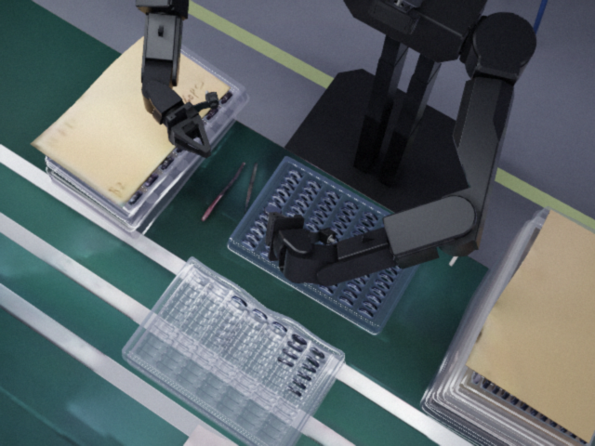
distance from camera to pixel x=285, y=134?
Estimated at 2.76m.
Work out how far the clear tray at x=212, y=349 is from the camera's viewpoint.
Roughly 1.65m.
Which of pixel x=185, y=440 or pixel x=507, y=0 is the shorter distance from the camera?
That would be pixel x=185, y=440.
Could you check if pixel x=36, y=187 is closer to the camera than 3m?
yes
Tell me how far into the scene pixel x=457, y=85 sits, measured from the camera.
2.85m from the camera.
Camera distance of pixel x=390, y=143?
Its depth is about 2.17m.
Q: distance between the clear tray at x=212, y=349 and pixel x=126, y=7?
Roughly 1.80m in a straight line.
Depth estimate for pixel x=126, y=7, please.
I'd estimate 2.94m.
